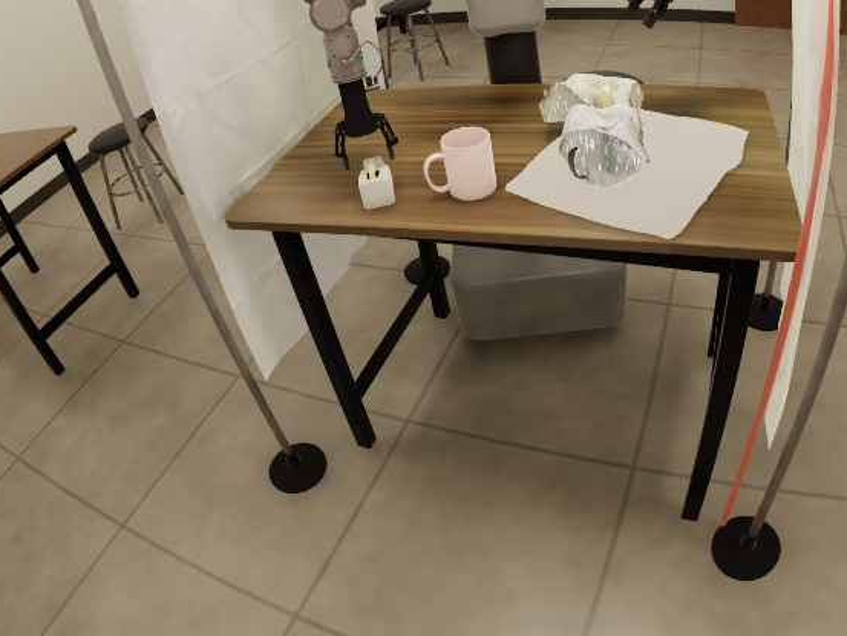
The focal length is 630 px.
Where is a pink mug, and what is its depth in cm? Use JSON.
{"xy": [469, 158], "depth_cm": 97.9}
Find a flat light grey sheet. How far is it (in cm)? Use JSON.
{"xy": [644, 198], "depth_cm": 93.8}
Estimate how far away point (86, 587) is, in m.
1.331
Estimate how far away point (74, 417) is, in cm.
186.4
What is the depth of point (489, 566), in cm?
125.7
